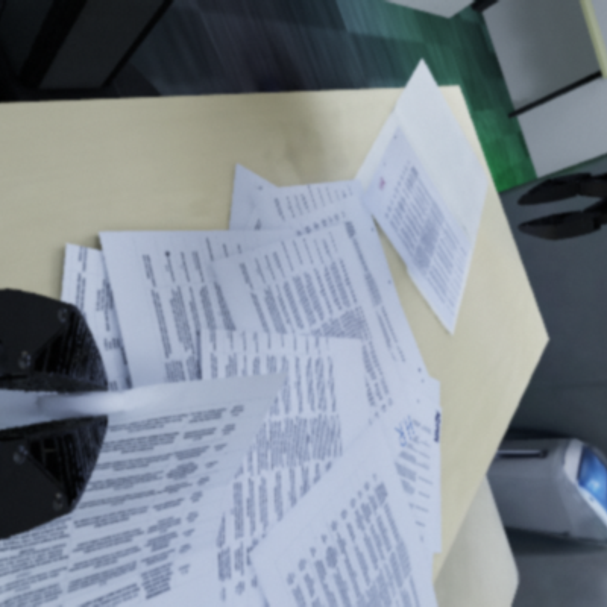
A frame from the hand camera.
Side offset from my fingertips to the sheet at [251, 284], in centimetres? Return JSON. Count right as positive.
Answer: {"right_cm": 3.9}
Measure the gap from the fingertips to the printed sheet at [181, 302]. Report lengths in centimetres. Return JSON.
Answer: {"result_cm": 16.8}
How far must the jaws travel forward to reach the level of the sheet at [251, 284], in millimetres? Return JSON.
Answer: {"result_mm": 202}
